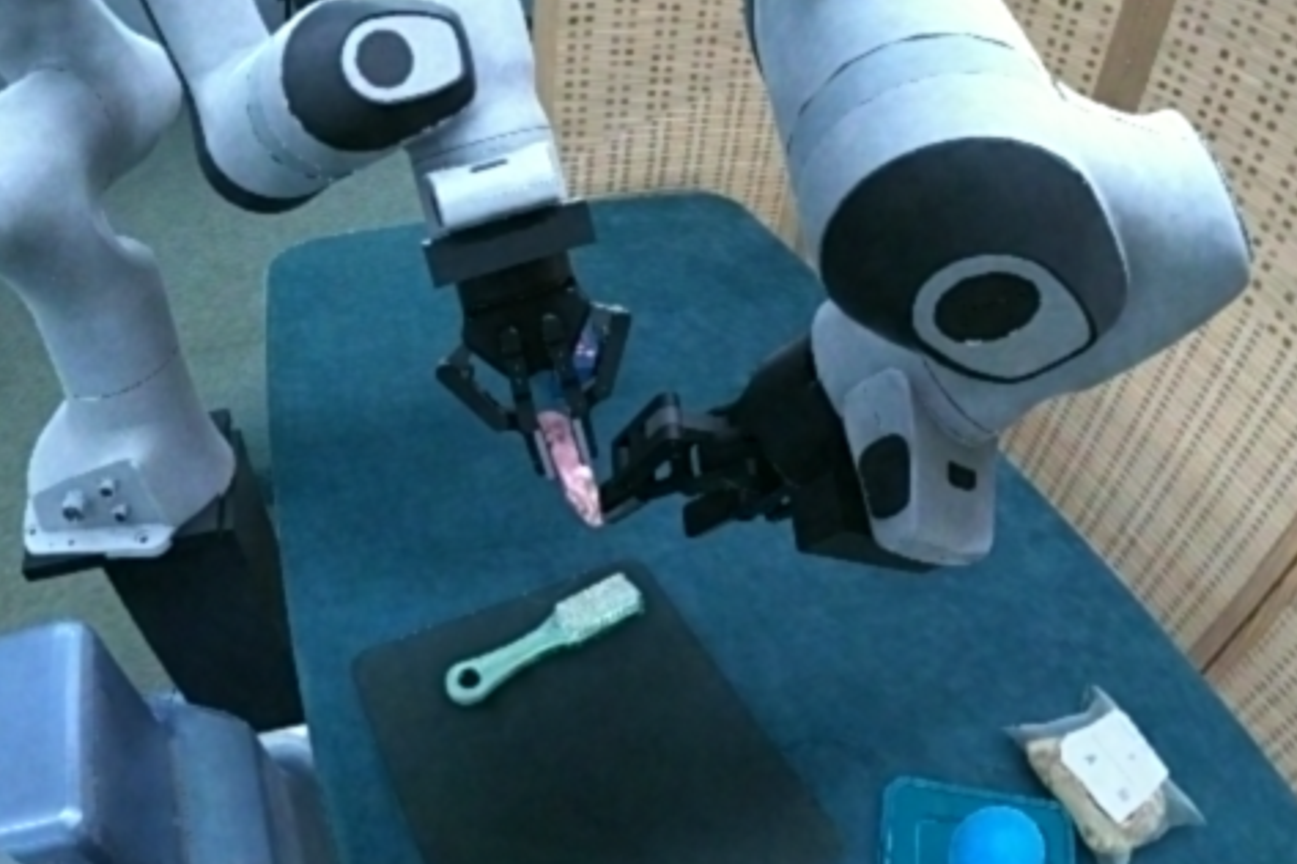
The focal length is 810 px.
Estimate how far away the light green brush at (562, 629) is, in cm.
60.0
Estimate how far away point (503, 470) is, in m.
0.707
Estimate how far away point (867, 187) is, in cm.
19.9
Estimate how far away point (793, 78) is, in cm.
23.1
